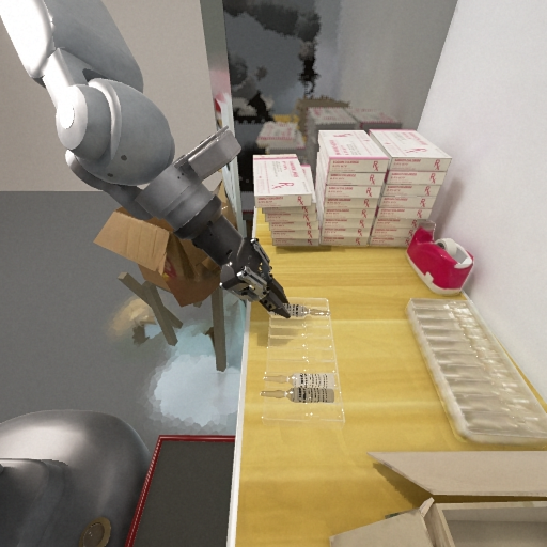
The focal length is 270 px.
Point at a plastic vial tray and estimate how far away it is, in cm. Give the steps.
Position in the image: (455, 356)
Opposite edges: (450, 299), (508, 445)
Size in the image = √((508 - 450)² + (445 - 299)²) = 157 px
Actual size ≈ 20.5 cm
Depth = focal length × actual size / size in the image = 270 × 20.5 / 157 = 35.3 cm
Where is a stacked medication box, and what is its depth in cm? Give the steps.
Position in the image: (364, 155)
Opposite edges: (321, 151), (383, 151)
Size in the image = 383 - 321 = 62 px
Actual size ≈ 12.0 cm
Depth = focal length × actual size / size in the image = 270 × 12.0 / 62 = 52.3 cm
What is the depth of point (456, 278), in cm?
46.6
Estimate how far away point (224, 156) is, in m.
0.250
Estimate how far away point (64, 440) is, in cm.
73.2
